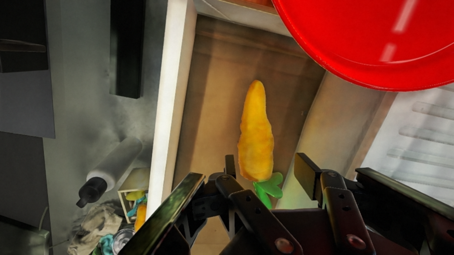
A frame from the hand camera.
- Is the pointing axis of your fingers within 40 mm of the point at (265, 91)? True or false?
- false
- what depth is the carrot plushie at (253, 122) at
In millimeters, please.
- Approximately 201 mm.
- Aligning with the carrot plushie at (253, 122). Lateral correction? Vertical correction? In millimeters, please.
- Roughly 3 mm to the left and 26 mm up.
- how much to move the arm left or right and up or down so it lines up with the point at (278, 195)
In millimeters, please.
- It needs 31 mm to the right and 67 mm down.
- Does the point at (225, 15) lie left or right of the jaws?
- From what I can see, left.
- Find the gripper-frame vertical offset from the pointing axis to the point at (225, 15). In millimeters, please.
- Move 121 mm up.
